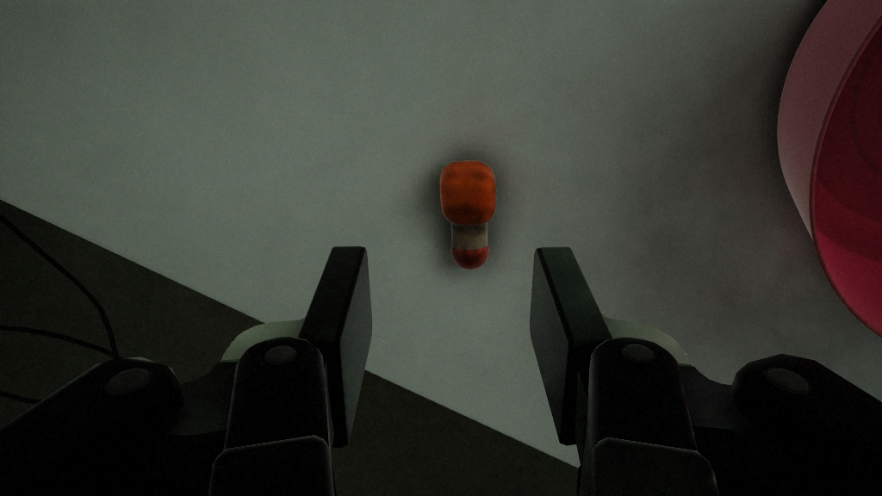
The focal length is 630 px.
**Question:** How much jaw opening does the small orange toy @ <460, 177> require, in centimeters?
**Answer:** ~1.5 centimeters

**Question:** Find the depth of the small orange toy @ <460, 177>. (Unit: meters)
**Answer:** ~0.181 meters

